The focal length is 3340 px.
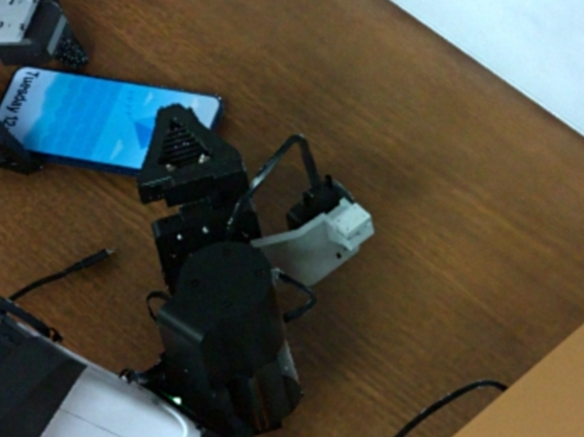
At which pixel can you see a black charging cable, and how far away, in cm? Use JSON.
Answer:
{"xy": [401, 436], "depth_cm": 188.9}

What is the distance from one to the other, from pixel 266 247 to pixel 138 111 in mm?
259

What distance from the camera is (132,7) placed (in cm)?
237.4

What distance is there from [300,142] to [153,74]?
329 mm

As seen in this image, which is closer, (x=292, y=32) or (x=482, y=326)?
(x=482, y=326)

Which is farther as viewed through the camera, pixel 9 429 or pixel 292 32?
pixel 292 32

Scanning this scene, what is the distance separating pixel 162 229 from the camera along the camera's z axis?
81.17 inches

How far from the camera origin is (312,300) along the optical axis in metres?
2.000

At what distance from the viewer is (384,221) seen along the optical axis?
7.309ft

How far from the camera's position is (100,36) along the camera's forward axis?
7.753ft

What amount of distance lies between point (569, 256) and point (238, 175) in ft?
0.840

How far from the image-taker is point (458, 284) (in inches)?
86.13

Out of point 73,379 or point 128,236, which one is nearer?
point 73,379

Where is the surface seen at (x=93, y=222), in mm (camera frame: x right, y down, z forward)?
(-135, 3, 2266)

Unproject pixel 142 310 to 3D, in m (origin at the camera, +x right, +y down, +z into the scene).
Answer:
(-0.099, 0.061, 2.216)

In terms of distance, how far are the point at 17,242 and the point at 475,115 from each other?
32.3 cm

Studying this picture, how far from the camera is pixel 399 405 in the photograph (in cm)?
213.9

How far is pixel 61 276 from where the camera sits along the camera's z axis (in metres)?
2.234
